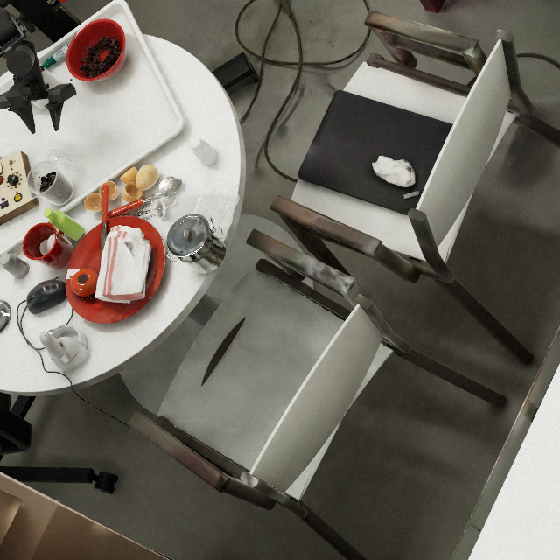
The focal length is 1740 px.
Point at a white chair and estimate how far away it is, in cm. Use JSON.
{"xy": [326, 207], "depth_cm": 410.3}
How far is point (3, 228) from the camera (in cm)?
407.5
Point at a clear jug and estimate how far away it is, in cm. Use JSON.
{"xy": [62, 197], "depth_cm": 399.2}
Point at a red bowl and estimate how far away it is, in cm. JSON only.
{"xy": [89, 36], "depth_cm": 414.1}
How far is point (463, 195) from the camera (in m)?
3.808
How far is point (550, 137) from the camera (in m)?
4.090
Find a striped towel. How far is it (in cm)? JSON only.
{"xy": [127, 262], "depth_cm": 378.6}
